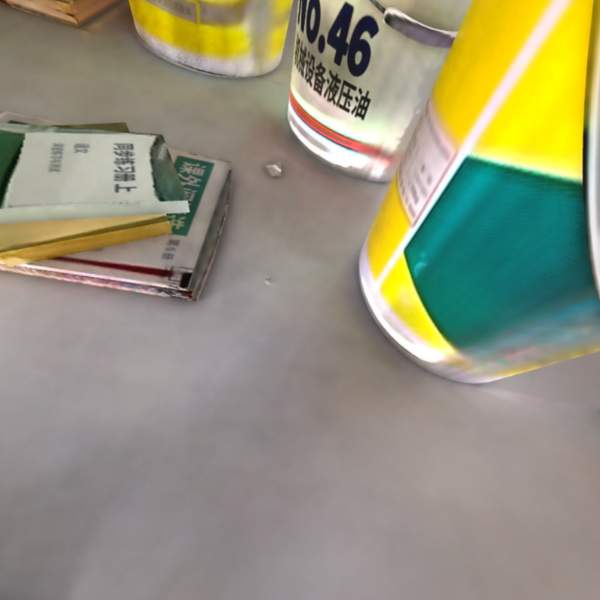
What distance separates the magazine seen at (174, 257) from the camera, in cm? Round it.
31 cm

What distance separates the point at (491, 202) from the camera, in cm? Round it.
16 cm

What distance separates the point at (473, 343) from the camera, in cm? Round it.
24 cm

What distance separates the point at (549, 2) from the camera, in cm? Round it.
11 cm

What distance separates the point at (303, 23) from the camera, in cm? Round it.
36 cm

